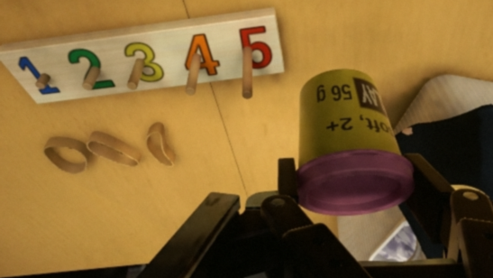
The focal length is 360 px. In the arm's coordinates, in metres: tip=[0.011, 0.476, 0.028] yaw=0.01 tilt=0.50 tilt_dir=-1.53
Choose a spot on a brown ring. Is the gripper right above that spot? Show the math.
Brown ring: pixel (77, 145)
Going straight down, the gripper lands at: (345, 162)
Offset right in the picture ≈ -0.229 m
Offset up in the picture ≈ -0.137 m (measured parallel to the ground, though from here the point appears above the landing spot)
Picture right, in the arm's axes = (cos(yaw), sin(yaw)) = (cos(0.01), sin(0.01)) = (1.000, 0.010)
Picture up, in the arm's axes = (-sin(yaw), cos(yaw)) = (-0.010, 1.000)
Move = offset right × picture right + offset up × picture up = -0.229 × (1.000, 0.010) + (-0.137) × (-0.010, 1.000) = (-0.228, -0.139) m
Target = tip + move = (0.011, 0.476) + (-0.228, -0.139) = (-0.217, 0.337) m
Distance to move = √((-0.228)² + (-0.139)²) = 0.267 m
Lined up (within 0.02 m)? 0.267 ≥ 0.02, so no
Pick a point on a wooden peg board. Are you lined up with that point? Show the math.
Wooden peg board: pixel (29, 60)
Going straight down, the gripper lands at: (345, 162)
Offset right in the picture ≈ -0.220 m
Offset up in the picture ≈ -0.029 m (measured parallel to the ground, though from here the point appears above the landing spot)
Picture right, in the arm's axes = (cos(yaw), sin(yaw)) = (cos(0.01), sin(0.01)) = (1.000, 0.010)
Picture up, in the arm's axes = (-sin(yaw), cos(yaw)) = (-0.010, 1.000)
Move = offset right × picture right + offset up × picture up = -0.220 × (1.000, 0.010) + (-0.029) × (-0.010, 1.000) = (-0.220, -0.031) m
Target = tip + move = (0.011, 0.476) + (-0.220, -0.031) = (-0.209, 0.445) m
Distance to move = √((-0.220)² + (-0.031)²) = 0.222 m
Lined up (within 0.02 m)? 0.222 ≥ 0.02, so no
